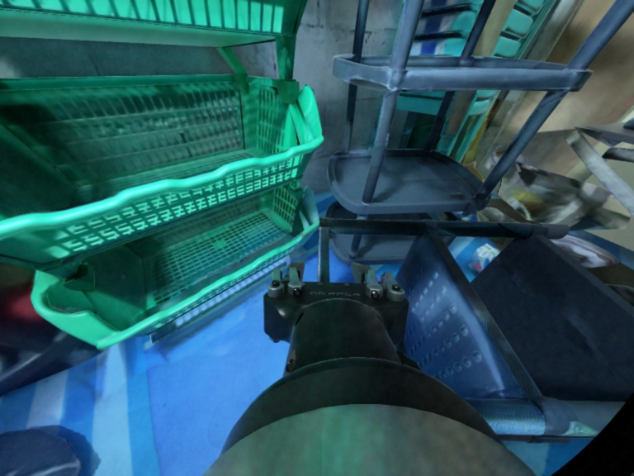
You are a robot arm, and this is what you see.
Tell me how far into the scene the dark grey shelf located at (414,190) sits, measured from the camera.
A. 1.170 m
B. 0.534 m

B

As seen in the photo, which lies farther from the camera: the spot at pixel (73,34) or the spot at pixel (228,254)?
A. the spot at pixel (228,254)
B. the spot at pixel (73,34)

A

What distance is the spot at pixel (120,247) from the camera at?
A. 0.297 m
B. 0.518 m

B

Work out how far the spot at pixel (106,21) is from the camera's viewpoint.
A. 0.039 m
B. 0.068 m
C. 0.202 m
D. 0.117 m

C

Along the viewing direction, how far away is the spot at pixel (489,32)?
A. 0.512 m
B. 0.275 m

A

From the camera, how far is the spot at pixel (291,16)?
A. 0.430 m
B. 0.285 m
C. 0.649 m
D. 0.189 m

B

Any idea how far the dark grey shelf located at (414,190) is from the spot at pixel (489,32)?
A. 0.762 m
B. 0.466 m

B

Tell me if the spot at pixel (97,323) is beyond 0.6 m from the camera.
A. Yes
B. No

B

